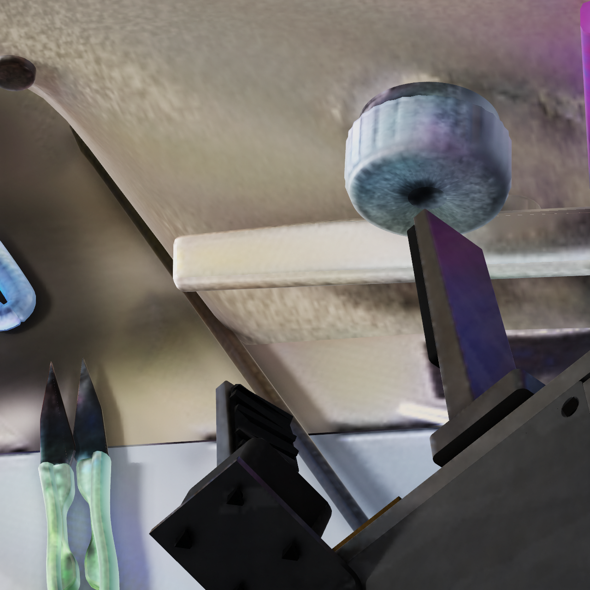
> Which has the larger depth value, the ribbed round knob located at (437,161) or the green thread snips located at (54,447)? Reply in plain English.
The green thread snips is farther.
> does the cream rectangular lever located at (274,254) exceed 100 cm in distance from the camera
No.
> How far does the camera sit from the point at (373,203)? In cm, please. Reply in plain English.
61 cm or so.
> Which is at a greater distance from the camera, the point at (506,417) or the point at (167,439)? Reply in plain English.
The point at (167,439) lies farther out.
> does the point at (249,442) sit further than 20 cm away from the lens
Yes.
> How far away does the point at (384,183) sit from the point where this was shot? In cm, please. Reply in plain English.
The camera is 60 cm from the point at (384,183).
> Check whether the distance from the camera to the point at (550,265) exceeds 28 cm.
Yes.
